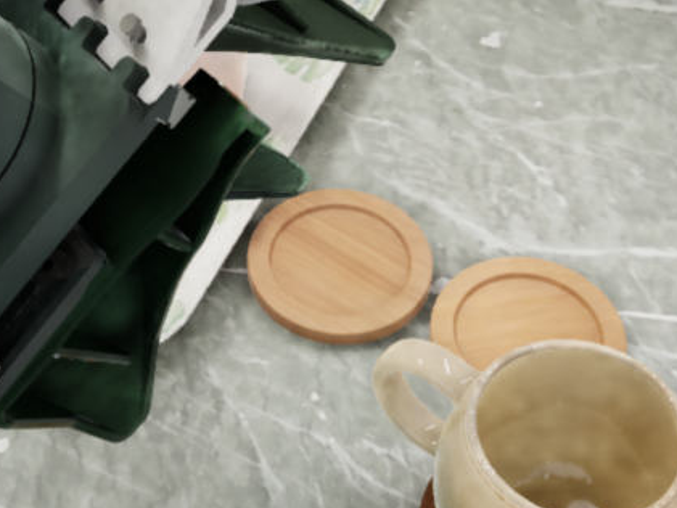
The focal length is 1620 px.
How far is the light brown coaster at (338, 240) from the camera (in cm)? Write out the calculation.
Real size ≈ 9.0 cm
Opposite edges: (247, 266), (432, 266)
Size in pixels = 432 − 247 = 185 px
Distance from the camera = focal length × real size / size in pixels = 1620 × 9.0 / 185 = 78.8 cm
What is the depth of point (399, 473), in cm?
72.4
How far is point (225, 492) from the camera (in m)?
0.720
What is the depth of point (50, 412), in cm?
42.7
